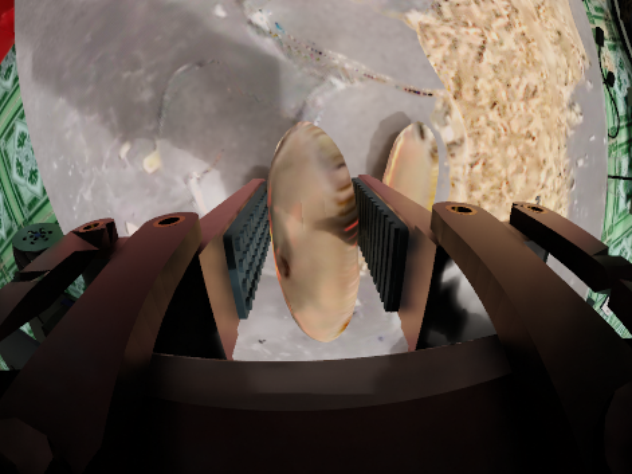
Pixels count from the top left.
Distance of the point at [83, 118] from camera < 90 millimetres? Write 1 for yes and 0 for no.
0
Could you check if the point at [283, 128] is closer to the camera than 69 millimetres? Write 1 for yes and 0 for no.
0
What depth does the camera see the point at [451, 325] at in mm? Tell me briefly.
Roughly 47 millimetres.
I want to know how far the point at [478, 445] is from the camera. Measure in mm. Answer in a sentence.
The point at [478, 445] sits about 12 millimetres away.
